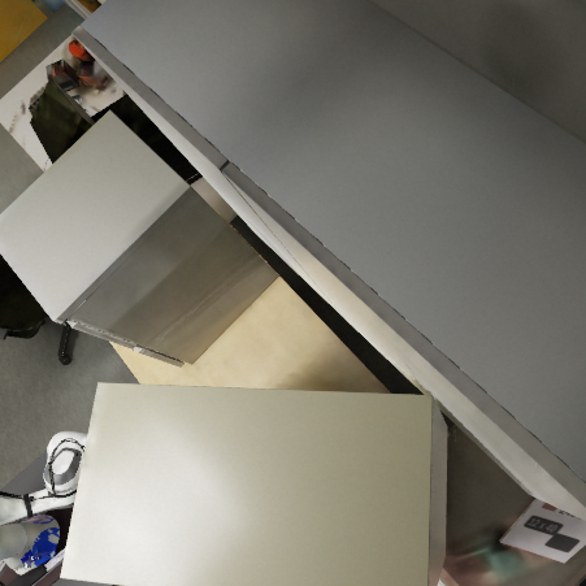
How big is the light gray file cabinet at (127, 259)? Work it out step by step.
True span ≈ 76.0 cm
Edge pixels: (42, 174), (212, 344)
Apparent span = sqrt((212 - 42)^2 + (344 - 174)^2) = 240 px
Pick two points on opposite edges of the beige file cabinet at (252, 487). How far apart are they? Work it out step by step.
True span ≈ 75.4 cm
Edge pixels: (82, 466), (446, 512)
Apparent span = sqrt((446 - 82)^2 + (512 - 466)^2) = 367 px
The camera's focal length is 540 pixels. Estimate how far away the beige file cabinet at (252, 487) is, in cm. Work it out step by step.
Distance from the camera = focal length * true span / apparent span = 540 * 75.4 / 367 = 110.9 cm
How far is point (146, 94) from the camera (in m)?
0.765
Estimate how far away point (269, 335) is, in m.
1.944
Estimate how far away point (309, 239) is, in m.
0.650
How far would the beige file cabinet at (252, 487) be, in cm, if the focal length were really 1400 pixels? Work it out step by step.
Distance from the camera = focal length * true span / apparent span = 1400 * 75.4 / 367 = 287.6 cm
